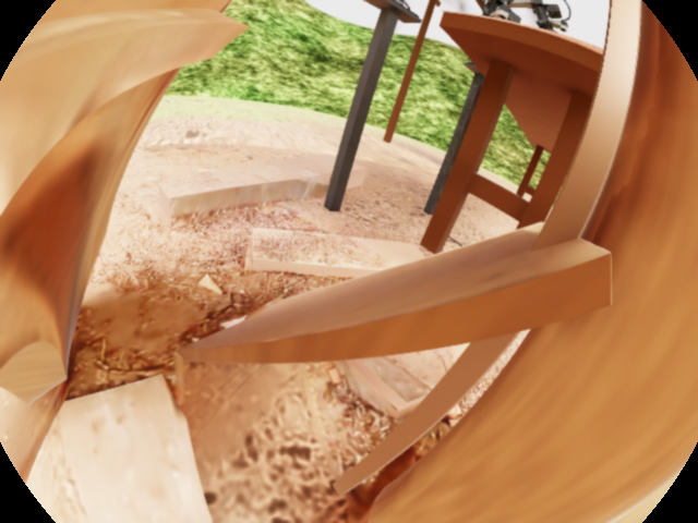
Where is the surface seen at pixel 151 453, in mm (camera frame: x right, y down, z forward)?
(-237, 230, 203)

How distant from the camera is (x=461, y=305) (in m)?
0.098

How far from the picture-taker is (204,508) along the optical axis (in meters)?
0.181

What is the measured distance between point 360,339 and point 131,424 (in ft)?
1.100

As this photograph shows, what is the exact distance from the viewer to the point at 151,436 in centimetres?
22.0

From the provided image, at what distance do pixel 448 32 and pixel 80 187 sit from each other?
0.882 meters

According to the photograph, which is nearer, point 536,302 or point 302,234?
point 536,302

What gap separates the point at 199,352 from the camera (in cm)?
28.3

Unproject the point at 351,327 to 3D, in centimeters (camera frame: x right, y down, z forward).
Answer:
(0.1, 3.3, 13.1)

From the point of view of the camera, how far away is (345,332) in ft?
0.444

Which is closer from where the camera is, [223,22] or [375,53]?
[223,22]

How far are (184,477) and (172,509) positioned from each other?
0.046m

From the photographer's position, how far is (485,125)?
703mm

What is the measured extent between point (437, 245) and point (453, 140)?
1.992ft

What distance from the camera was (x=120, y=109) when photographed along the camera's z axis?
11.9 cm

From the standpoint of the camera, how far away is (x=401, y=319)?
0.376ft
